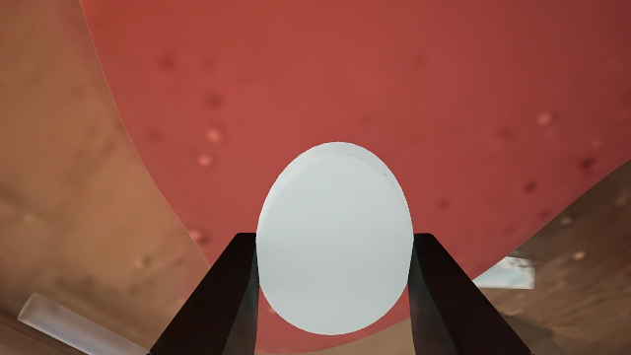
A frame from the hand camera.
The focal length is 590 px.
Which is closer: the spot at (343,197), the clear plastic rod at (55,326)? the spot at (343,197)
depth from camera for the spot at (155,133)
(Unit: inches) 4.5 inches
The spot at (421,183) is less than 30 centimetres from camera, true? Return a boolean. true
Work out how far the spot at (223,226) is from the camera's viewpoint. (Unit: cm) 12.9 centimetres
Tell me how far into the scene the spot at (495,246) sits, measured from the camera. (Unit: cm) 13.6 centimetres
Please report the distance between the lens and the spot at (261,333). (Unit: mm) 154 millimetres
